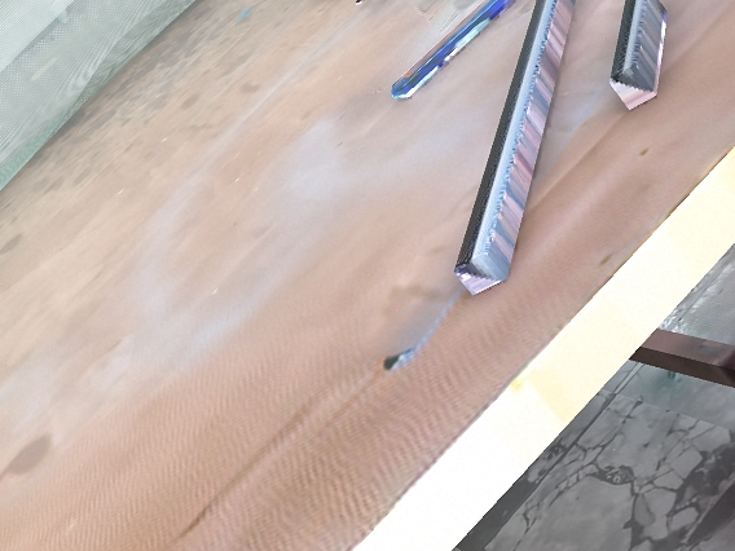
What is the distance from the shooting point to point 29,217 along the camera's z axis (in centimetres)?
91.2

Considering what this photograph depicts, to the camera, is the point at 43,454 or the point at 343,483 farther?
the point at 43,454

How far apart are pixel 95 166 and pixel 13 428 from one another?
36.9 cm

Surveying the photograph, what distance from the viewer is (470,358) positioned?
0.329m

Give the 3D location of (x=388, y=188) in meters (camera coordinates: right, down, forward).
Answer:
(0.008, -0.032, 0.475)

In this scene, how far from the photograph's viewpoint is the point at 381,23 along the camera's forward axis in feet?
2.181

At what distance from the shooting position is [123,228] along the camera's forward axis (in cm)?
70.2

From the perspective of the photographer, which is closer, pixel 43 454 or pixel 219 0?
pixel 43 454

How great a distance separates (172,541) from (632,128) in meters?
0.174

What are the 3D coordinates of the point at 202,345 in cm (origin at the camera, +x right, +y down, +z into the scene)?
(-6.0, 2.6, 47.5)

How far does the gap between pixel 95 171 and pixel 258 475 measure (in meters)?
0.557

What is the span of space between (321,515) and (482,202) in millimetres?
107

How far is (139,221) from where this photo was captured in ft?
2.263

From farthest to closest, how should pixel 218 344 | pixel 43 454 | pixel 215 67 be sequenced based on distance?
pixel 215 67 → pixel 43 454 → pixel 218 344

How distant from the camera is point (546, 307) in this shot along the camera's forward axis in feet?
1.061

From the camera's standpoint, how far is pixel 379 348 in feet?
1.215

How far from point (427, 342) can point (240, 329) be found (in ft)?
0.411

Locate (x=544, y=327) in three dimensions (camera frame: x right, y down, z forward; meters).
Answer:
(0.043, 0.013, 0.316)

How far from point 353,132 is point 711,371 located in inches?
40.93

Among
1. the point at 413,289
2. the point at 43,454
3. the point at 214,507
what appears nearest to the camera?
the point at 214,507

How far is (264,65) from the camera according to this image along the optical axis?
0.776 metres

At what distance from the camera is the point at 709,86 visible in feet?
1.186

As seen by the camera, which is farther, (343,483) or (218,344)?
(218,344)
